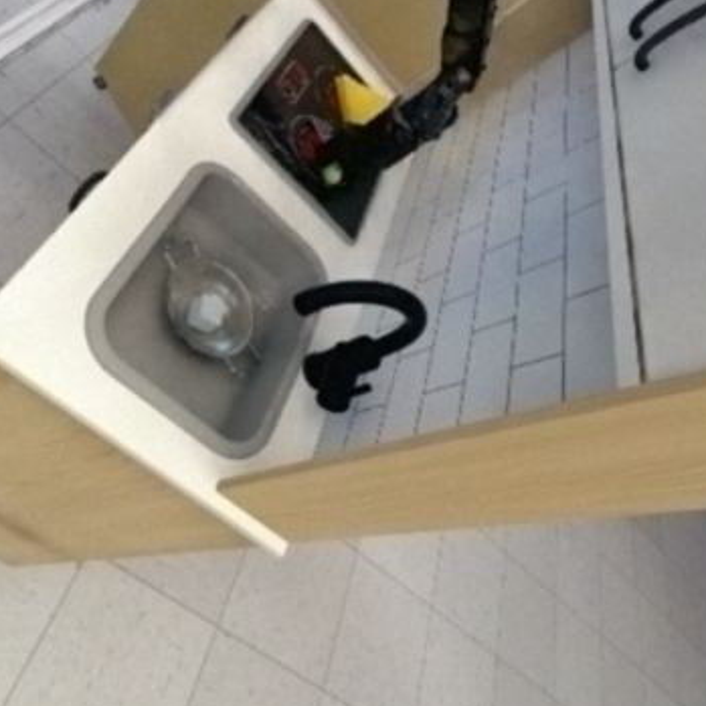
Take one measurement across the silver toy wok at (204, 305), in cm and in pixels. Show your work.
Actual span ≈ 8.4 cm
Edge pixels: (168, 309), (252, 302)
Apparent span = √((252 − 168)² + (309 − 302)²) = 84 px
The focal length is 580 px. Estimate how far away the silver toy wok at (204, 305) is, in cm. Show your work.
Distance from the camera = focal length × actual span / apparent span = 580 × 8.4 / 84 = 58.0 cm
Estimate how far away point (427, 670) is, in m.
1.438
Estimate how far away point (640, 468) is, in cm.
25.2
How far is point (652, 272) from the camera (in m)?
0.269
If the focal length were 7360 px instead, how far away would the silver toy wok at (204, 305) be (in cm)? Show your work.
Distance from the camera = focal length × actual span / apparent span = 7360 × 8.4 / 84 = 736.0 cm
